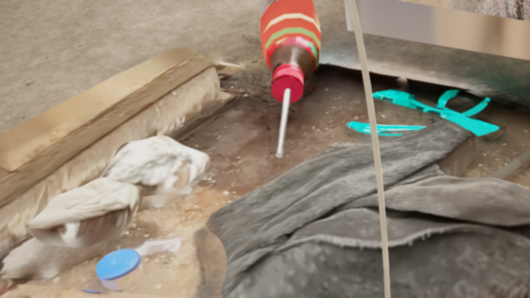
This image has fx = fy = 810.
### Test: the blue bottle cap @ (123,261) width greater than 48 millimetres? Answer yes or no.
No.

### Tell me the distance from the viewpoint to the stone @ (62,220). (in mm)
569 millimetres.

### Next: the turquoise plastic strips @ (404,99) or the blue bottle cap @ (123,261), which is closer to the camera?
The blue bottle cap.

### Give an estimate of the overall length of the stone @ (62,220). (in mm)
83 millimetres.

